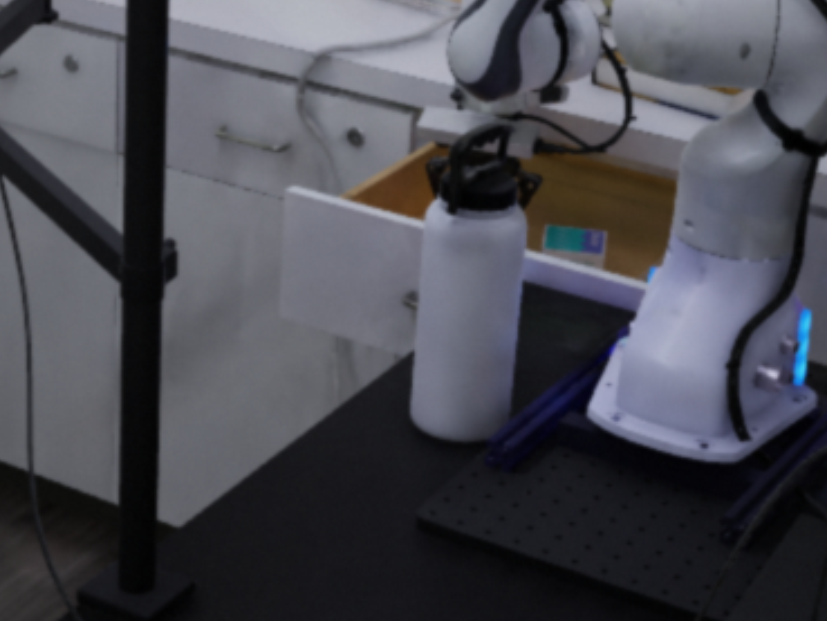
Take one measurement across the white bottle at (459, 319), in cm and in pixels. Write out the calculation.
Actual span ~ 8.7 cm
Edge pixels: (417, 316), (517, 324)
Span in the image = sqrt((517 - 417)**2 + (324 - 316)**2) = 100 px
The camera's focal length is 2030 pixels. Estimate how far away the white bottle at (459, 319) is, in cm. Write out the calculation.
Distance = focal length * actual span / span in the image = 2030 * 8.7 / 100 = 176.6 cm
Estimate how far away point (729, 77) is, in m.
1.673
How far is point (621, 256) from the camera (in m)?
2.410
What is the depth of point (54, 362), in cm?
296.1
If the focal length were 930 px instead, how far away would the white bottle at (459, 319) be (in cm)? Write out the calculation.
Distance = focal length * actual span / span in the image = 930 * 8.7 / 100 = 80.9 cm
